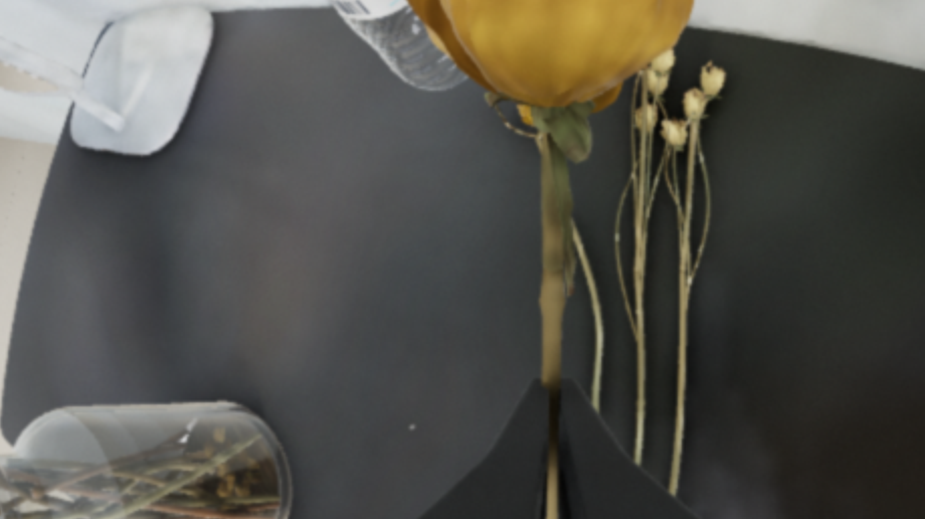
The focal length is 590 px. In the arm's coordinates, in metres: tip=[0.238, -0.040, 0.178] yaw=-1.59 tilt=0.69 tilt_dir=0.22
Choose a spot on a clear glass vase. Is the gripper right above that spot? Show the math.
Clear glass vase: at (198, 463)
Spot straight below the gripper: (619, 371)
Gap right in the image ~ -0.207 m
Gap up in the image ~ -0.057 m
Image right, in the arm's axes = (cos(yaw), sin(yaw)) = (cos(-1.59), sin(-1.59)) = (-0.019, -1.000)
Image up, in the arm's axes = (-sin(yaw), cos(yaw)) = (1.000, -0.019)
Move = gap right * image right + gap up * image up = -0.207 * (-0.019, -1.000) + (-0.057) * (1.000, -0.019) = (-0.053, 0.208) m
Goal = tip + move = (0.238, -0.040) + (-0.053, 0.208) = (0.185, 0.168) m
Distance to move = sqrt((-0.053)**2 + 0.208**2) = 0.215 m
Lined up (within 0.02 m)? 0.215 >= 0.02, so no
